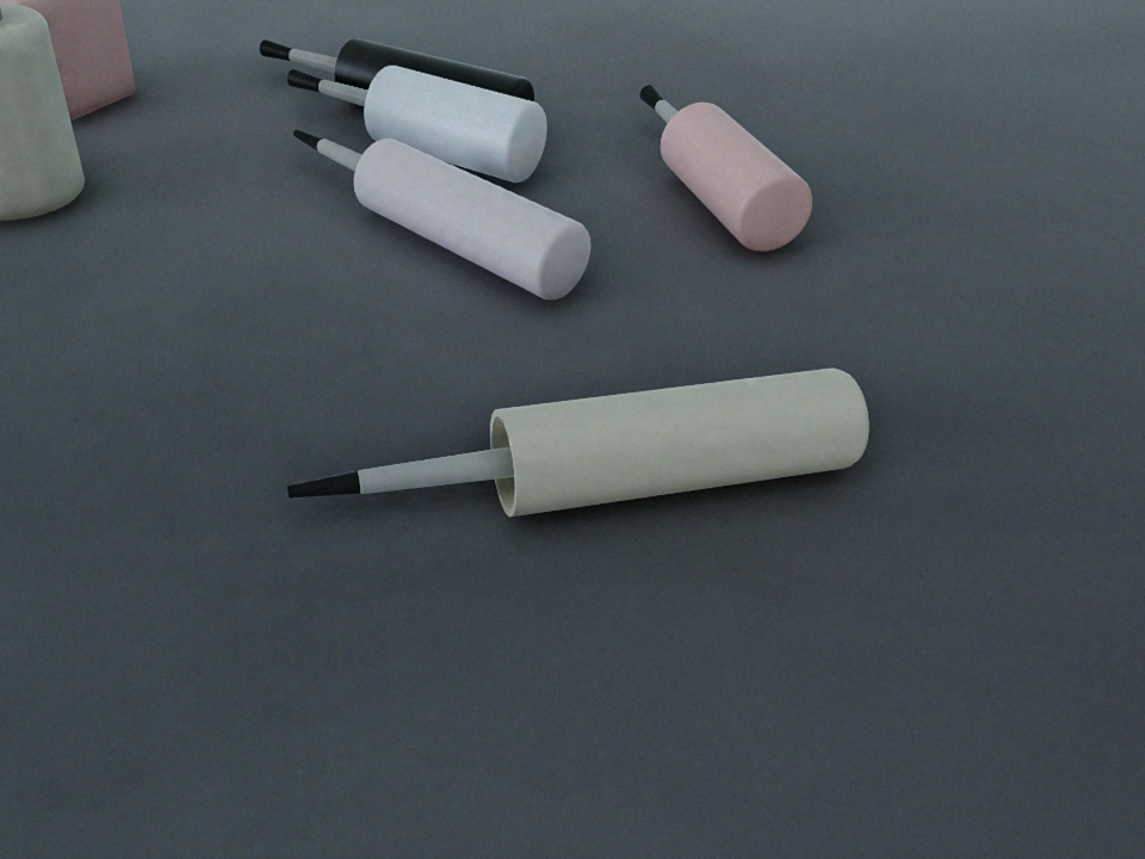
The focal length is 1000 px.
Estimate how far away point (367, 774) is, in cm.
11.5
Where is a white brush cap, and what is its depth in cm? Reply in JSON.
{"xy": [421, 104], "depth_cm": 23.3}
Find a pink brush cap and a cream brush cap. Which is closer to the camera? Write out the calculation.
Pink brush cap: at (731, 167), depth ~ 21.1 cm
Cream brush cap: at (620, 462), depth ~ 14.1 cm
Depths: 14.1 < 21.1
Closer: cream brush cap
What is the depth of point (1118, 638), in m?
0.13
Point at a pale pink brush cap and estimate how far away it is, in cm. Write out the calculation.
Pixel: (558, 255)
Edge pixels: (421, 236), (456, 167)
Apparent size = sqrt((456 - 421)**2 + (236 - 167)**2) = 77 px
Physical size ~ 1.6 cm
Distance from the camera = focal length * physical size / apparent size = 1000 * 1.6 / 77 = 20.8 cm
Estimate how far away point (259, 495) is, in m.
0.15
